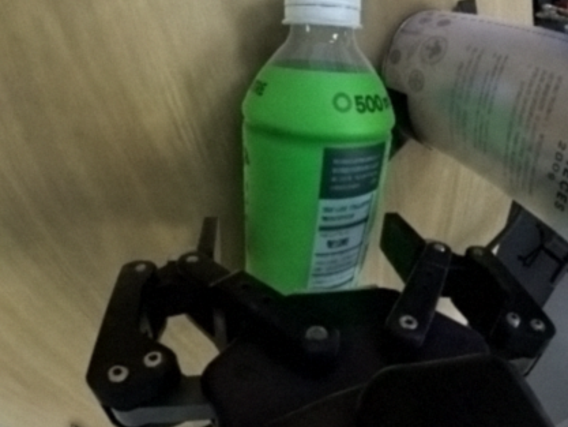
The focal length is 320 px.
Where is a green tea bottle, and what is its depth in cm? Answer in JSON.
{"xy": [308, 229], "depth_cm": 12.5}
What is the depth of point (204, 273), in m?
0.105
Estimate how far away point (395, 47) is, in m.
0.149
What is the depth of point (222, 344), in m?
0.103
